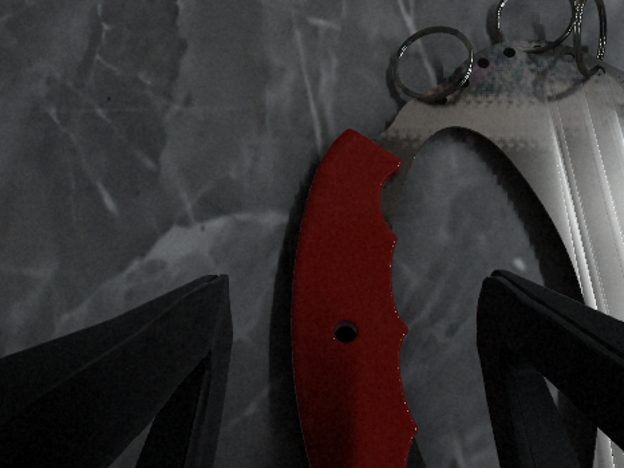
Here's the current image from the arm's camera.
Seen from the camera, of the surface at <99, 67> and the surface at <221, 311> the further one is the surface at <99, 67>.
The depth of the surface at <508, 15> is 18.2 cm.
Relative to the camera, the surface at <445, 82> sits at a depth of 17.0 cm.
The distance between the lens and the surface at <421, 431> is 14.4 cm.
The scene depth at the surface at <281, 101> is 17.5 cm.
In the real scene, the surface at <99, 67> and the surface at <281, 101> are separated by 5.8 cm, point to point.
